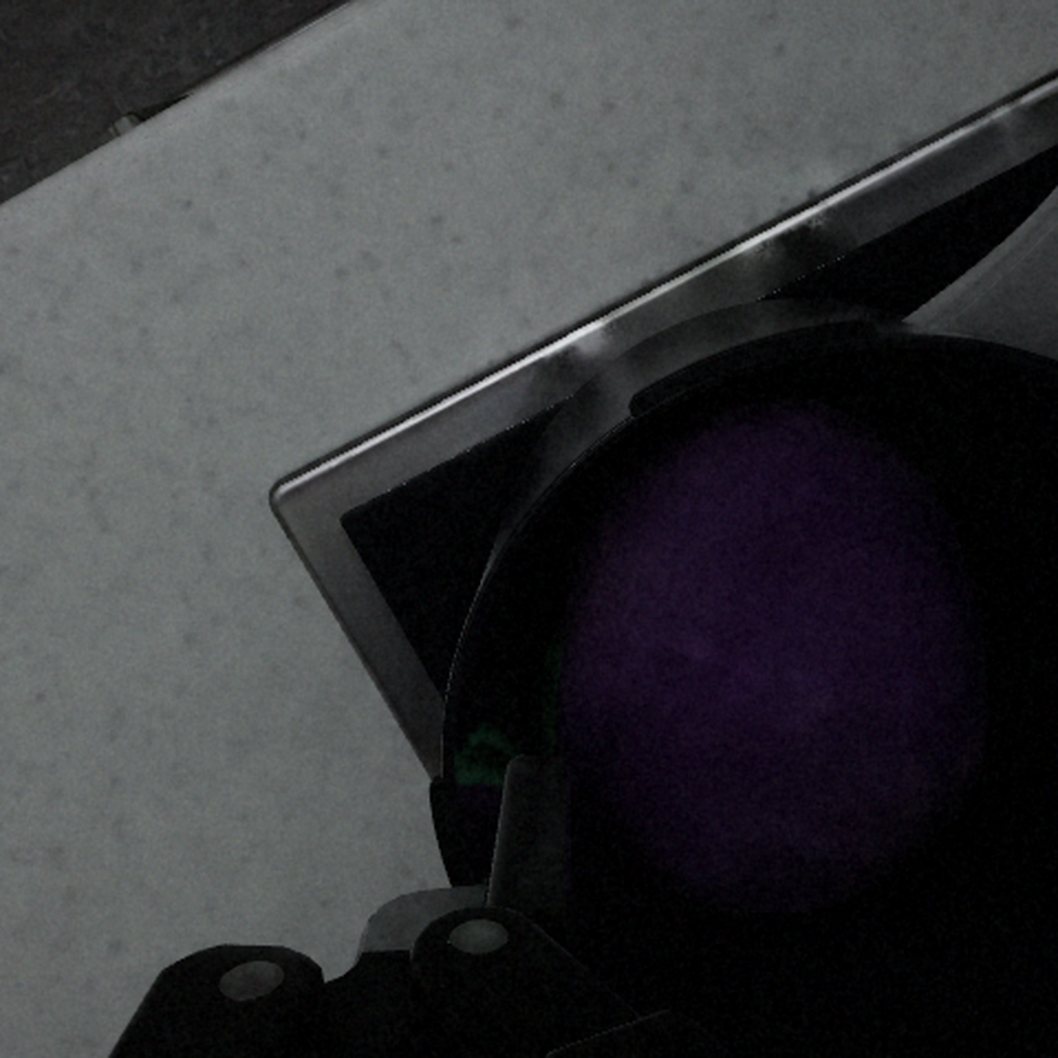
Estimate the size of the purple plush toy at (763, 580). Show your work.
Real span ≈ 8.2 cm
Endpoints: (763, 396), (763, 911)
Apparent span = 911 - 396 = 515 px
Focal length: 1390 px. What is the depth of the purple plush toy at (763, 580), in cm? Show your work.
Depth = focal length × real span / apparent span = 1390 × 8.2 / 515 = 22.1 cm
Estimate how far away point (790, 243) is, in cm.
24.7
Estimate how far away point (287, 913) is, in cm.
28.8
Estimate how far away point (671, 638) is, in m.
0.207
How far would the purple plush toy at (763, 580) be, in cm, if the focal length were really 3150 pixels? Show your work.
Depth = focal length × real span / apparent span = 3150 × 8.2 / 515 = 50.2 cm
